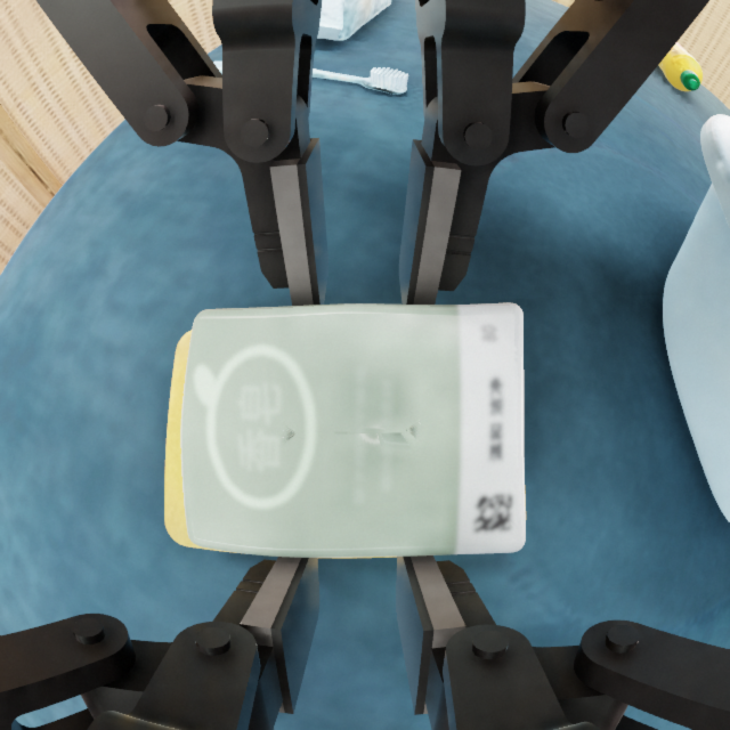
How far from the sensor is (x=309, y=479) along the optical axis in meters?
0.067

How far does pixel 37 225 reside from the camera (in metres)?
0.161

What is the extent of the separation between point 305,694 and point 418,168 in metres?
0.170

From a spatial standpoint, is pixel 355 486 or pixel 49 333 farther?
pixel 49 333

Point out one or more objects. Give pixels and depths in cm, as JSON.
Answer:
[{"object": "toothbrush", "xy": [384, 82], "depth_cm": 18.4}, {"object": "green soap box", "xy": [347, 445], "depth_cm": 6.8}]

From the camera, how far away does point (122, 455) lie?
12.2cm

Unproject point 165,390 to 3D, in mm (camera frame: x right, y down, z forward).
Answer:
(-80, 10, 131)

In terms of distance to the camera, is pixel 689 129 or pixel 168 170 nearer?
pixel 168 170

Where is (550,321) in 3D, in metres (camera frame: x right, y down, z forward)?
(0.081, -0.019, 0.144)

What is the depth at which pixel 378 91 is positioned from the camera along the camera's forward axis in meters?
0.193

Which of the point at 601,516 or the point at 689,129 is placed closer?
the point at 601,516

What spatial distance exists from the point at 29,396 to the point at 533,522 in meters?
0.237

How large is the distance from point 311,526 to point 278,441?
0.059ft

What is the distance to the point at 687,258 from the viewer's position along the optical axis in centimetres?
11.6

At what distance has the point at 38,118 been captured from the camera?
14.34 inches

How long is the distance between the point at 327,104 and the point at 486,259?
0.144m

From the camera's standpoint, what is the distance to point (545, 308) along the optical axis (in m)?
0.145

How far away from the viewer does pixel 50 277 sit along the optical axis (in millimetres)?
148
